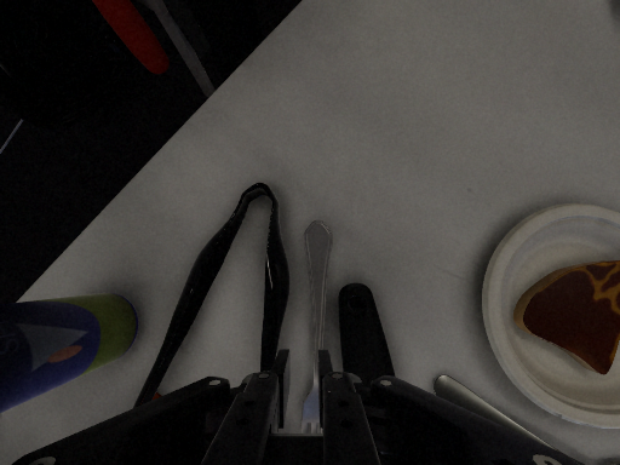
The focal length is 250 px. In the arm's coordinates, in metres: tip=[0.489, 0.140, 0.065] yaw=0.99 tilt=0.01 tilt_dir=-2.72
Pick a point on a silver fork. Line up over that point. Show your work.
Silver fork: pixel (315, 246)
Going straight down, the gripper lands at: (305, 345)
Offset right in the picture ≈ 0.008 m
Offset up in the picture ≈ 0.073 m
Picture right, in the arm's axes = (cos(yaw), sin(yaw)) = (cos(0.99), sin(0.99)) = (0.549, 0.836)
Picture up, in the arm's axes = (-sin(yaw), cos(yaw)) = (-0.836, 0.549)
Move = offset right × picture right + offset up × picture up = 0.008 × (0.549, 0.836) + 0.073 × (-0.836, 0.549) = (-0.057, 0.047) m
Target = tip + move = (0.489, 0.140) + (-0.057, 0.047) = (0.432, 0.187) m
Distance to move = √((-0.057)² + 0.047²) = 0.074 m
Already lined up (within 0.02 m)? 0.074 ≥ 0.02, so no
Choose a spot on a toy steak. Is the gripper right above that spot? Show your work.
Toy steak: pixel (586, 298)
Going straight down, the gripper lands at: (305, 345)
Offset right in the picture ≈ 0.196 m
Offset up in the picture ≈ 0.034 m
Picture right, in the arm's axes = (cos(yaw), sin(yaw)) = (cos(0.99), sin(0.99)) = (0.549, 0.836)
Picture up, in the arm's axes = (-sin(yaw), cos(yaw)) = (-0.836, 0.549)
Move = offset right × picture right + offset up × picture up = 0.196 × (0.549, 0.836) + 0.034 × (-0.836, 0.549) = (0.079, 0.183) m
Target = tip + move = (0.489, 0.140) + (0.079, 0.183) = (0.568, 0.323) m
Distance to move = √(0.079² + 0.183²) = 0.199 m
Lined up (within 0.02 m)? 0.199 ≥ 0.02, so no
